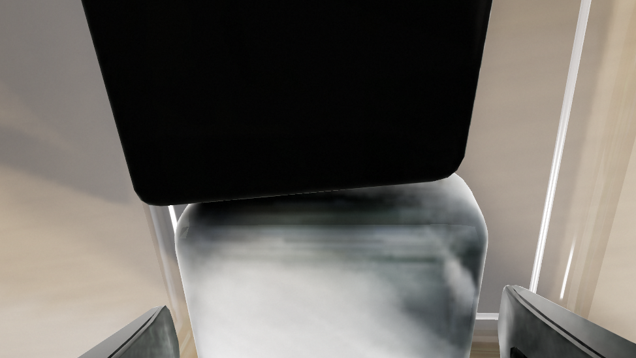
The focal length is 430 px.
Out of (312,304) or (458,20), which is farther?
(312,304)

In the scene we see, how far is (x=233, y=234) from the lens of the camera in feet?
0.27

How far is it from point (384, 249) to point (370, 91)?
0.097 ft

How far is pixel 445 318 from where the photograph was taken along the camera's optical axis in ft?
0.28

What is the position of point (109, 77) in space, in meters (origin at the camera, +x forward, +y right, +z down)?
(0.070, -0.034, -0.017)

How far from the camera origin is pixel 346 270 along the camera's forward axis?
81mm

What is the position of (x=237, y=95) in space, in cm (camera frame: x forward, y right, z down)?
(6.9, -1.3, -1.3)

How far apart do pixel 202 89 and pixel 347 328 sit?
5.4 centimetres

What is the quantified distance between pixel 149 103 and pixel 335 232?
0.04 meters

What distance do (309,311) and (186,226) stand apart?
0.03 meters

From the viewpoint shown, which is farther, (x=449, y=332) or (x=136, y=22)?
(x=449, y=332)

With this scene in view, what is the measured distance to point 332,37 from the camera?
6.4cm

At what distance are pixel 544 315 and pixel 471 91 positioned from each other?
0.04m

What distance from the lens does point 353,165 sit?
72mm

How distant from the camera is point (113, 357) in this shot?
68 mm

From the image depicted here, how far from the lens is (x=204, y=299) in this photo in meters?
0.09

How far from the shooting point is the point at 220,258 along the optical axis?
0.08m

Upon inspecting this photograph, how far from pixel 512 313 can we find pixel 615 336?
0.02 metres

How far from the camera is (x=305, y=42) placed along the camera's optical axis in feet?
0.21

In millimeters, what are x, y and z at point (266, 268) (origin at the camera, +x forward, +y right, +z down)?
(83, -10, 17)
